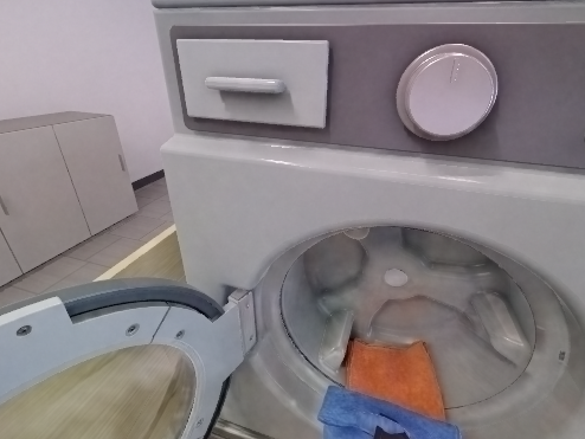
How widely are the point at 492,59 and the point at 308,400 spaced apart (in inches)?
13.76

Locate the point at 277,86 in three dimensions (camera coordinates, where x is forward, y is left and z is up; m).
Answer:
(0.149, 0.008, 0.079)

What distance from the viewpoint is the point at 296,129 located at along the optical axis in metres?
0.174

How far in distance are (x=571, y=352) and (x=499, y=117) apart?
0.189m

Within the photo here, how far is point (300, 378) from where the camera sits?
33.2cm

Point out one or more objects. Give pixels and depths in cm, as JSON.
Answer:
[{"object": "washing machine dial", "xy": [457, 86], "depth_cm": 11.6}, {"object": "washing machine soap drawer", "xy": [219, 65], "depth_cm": 16.5}]

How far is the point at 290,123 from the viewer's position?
6.63 inches

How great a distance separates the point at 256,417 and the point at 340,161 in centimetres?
32.0

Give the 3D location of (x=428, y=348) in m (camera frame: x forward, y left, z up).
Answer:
(0.352, -0.172, -0.155)

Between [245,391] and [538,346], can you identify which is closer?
[538,346]

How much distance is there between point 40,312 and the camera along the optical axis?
0.138 metres

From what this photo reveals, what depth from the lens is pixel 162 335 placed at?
0.648ft

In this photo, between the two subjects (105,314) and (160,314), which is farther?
(160,314)

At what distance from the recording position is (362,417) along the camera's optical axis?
20.4 cm

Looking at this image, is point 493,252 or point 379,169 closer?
point 379,169

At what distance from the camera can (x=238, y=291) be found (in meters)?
0.258

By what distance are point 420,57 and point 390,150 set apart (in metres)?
0.055

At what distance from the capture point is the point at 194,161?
0.645 ft
